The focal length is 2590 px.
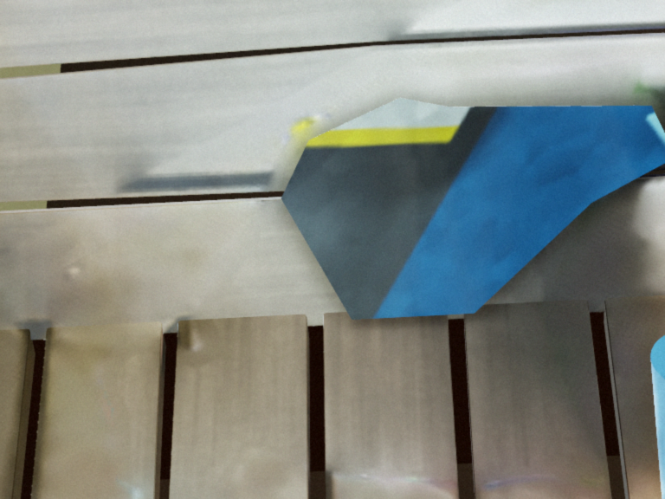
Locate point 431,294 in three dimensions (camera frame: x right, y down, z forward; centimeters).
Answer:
(4.3, 2.0, 111.9)

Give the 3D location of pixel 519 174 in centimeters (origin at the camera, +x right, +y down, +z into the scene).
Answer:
(8.1, -3.2, 111.4)

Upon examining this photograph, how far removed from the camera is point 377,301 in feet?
3.675

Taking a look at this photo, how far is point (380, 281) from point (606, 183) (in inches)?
4.18

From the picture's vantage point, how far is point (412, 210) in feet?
3.664

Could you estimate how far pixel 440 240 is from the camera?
3.666ft

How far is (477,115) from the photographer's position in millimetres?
1113

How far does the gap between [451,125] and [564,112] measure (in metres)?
0.049

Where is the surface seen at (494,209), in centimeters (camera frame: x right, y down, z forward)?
(7.0, -1.7, 111.6)

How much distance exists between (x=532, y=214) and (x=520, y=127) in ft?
0.123

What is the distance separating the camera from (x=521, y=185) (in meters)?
1.115

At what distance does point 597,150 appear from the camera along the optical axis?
111.2 centimetres

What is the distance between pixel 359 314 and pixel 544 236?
87 mm

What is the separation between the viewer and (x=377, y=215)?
111.8 cm

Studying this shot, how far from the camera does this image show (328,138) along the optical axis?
1116mm

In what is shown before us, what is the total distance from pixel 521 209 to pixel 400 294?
64 mm

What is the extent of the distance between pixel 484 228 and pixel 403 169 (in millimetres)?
43

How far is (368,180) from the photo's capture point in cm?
111.7
